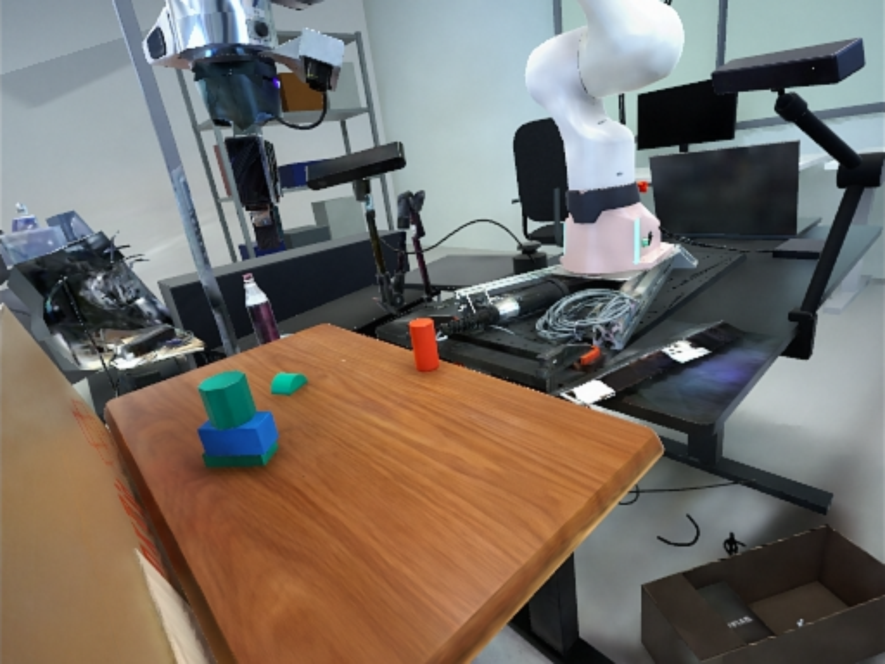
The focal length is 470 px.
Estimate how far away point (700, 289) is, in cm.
81.9
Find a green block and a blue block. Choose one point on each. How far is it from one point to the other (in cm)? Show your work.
Green block: at (223, 414), depth ≈ 41.0 cm
Blue block: at (263, 431), depth ≈ 42.3 cm
Gap in the image plane ≈ 3.5 cm
Depth gap = 42.3 − 41.0 = 1.3 cm
Distance = √(gap in the image plane² + depth gap²) = √(3.5² + 1.3²) = 3.7 cm
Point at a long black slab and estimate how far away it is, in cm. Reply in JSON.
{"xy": [704, 344], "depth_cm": 59.9}
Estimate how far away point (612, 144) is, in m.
0.743
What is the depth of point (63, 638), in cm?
15.8
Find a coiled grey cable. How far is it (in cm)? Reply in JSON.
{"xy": [614, 301], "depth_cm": 65.2}
